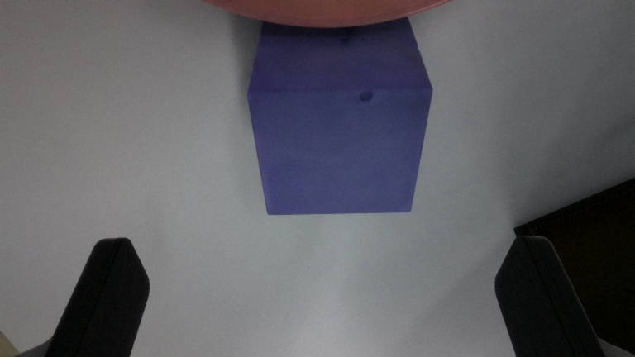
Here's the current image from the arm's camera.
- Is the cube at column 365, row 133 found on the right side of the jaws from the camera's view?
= Yes.
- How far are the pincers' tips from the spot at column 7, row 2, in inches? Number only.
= 6.4
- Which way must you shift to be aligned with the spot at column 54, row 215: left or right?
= left
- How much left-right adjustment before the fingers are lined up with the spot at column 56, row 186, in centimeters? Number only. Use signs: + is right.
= -15.1
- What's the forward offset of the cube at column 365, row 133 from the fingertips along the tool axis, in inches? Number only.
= 1.6
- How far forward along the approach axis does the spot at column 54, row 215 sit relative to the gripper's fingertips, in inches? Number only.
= 4.0
